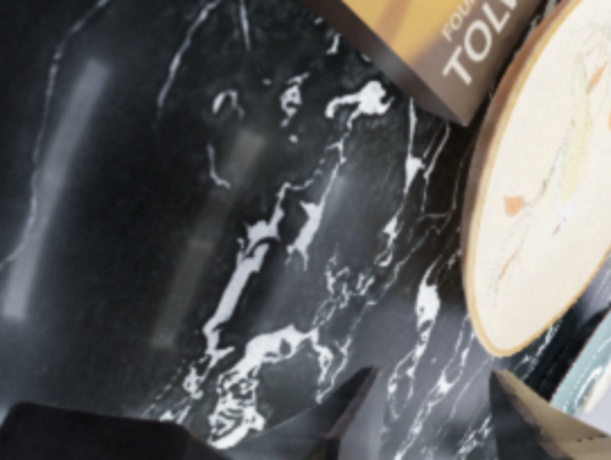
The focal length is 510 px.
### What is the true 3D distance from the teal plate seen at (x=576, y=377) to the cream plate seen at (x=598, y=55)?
0.421 m.

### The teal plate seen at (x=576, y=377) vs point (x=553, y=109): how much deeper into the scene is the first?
0.303 m.

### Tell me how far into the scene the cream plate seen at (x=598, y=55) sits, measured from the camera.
0.190 m.

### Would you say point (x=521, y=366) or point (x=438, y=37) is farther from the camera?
Point (x=521, y=366).

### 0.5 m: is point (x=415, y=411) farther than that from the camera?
Nope.

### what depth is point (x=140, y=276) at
0.114 m.

